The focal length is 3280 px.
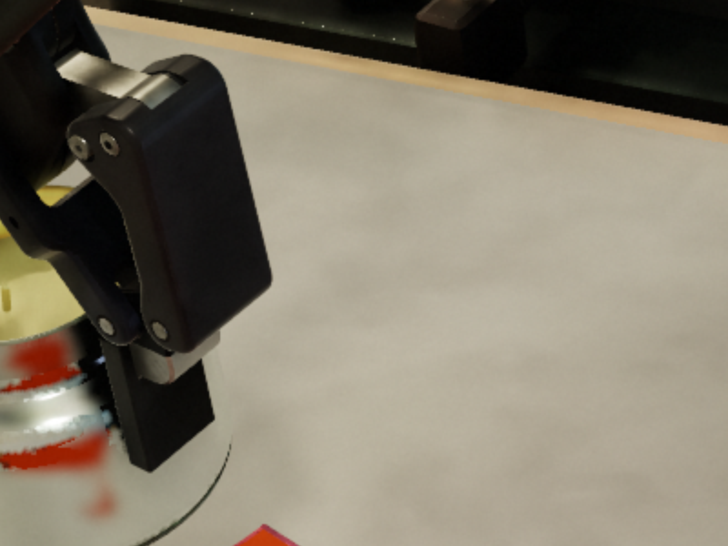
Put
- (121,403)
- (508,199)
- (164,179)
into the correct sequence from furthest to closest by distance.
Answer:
(508,199)
(121,403)
(164,179)

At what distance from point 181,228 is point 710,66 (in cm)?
36.5

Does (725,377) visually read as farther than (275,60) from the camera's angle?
No

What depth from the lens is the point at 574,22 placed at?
40.60 inches

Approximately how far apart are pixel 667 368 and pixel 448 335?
6.1 cm

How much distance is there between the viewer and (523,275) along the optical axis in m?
0.89

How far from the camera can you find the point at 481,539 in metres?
0.81

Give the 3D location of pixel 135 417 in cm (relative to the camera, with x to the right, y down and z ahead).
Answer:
(-5.0, 3.2, 72.1)

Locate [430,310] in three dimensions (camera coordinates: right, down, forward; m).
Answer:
(0.018, 0.010, 0.884)

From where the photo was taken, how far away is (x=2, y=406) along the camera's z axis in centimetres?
72.8

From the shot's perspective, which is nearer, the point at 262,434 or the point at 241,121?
the point at 262,434

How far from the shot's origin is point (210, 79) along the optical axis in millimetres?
666

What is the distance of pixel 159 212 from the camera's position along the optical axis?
0.66 metres

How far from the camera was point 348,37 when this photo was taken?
3.425ft

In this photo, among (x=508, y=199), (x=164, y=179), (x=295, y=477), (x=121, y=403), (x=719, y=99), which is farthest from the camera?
(x=719, y=99)

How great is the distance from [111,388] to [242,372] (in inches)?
6.06

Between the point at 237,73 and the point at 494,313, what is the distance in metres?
0.15

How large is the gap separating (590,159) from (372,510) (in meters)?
0.15

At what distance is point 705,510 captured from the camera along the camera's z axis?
31.69 inches

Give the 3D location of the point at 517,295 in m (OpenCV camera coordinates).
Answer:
(0.041, 0.006, 0.884)

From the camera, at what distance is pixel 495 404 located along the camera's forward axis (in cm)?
84.8

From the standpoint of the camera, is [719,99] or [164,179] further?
[719,99]

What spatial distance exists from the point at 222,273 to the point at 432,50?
0.31 m
